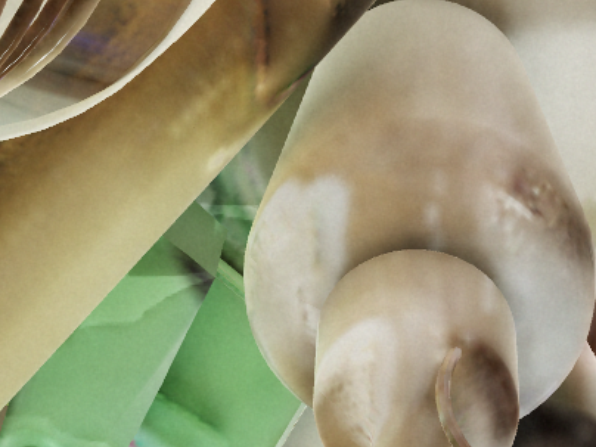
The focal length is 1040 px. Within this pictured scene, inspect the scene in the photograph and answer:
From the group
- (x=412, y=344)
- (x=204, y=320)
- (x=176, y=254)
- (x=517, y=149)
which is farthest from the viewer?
(x=204, y=320)

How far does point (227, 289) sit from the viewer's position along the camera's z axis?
217 millimetres

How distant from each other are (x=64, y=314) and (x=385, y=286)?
0.042 metres

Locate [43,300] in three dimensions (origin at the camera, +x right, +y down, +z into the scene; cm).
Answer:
(-3.0, 0.9, 12.5)

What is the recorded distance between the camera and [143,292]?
0.624 ft

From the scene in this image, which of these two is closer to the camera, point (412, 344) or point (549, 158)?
point (412, 344)

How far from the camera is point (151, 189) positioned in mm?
133

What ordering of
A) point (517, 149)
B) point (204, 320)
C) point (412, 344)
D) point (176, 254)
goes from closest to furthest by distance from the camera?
point (412, 344) → point (517, 149) → point (176, 254) → point (204, 320)

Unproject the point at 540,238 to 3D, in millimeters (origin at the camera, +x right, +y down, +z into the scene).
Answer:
(29, 2, 122)

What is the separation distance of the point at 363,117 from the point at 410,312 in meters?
0.036

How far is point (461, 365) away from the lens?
0.103 m

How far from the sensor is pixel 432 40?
0.165m

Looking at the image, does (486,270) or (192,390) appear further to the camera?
(192,390)

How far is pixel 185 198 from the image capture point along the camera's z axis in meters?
0.140

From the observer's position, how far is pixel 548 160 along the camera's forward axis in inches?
5.14

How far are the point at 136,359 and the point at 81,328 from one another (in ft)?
0.039

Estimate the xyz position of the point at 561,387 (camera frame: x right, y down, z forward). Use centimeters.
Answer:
(4.1, 2.5, 15.9)

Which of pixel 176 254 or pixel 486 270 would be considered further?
pixel 176 254

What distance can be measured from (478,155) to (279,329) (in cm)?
3.3

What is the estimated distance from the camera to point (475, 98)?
13.8cm

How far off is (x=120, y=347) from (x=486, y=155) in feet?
0.314

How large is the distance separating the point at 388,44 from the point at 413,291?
0.066 m

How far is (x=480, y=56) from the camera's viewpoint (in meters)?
0.162
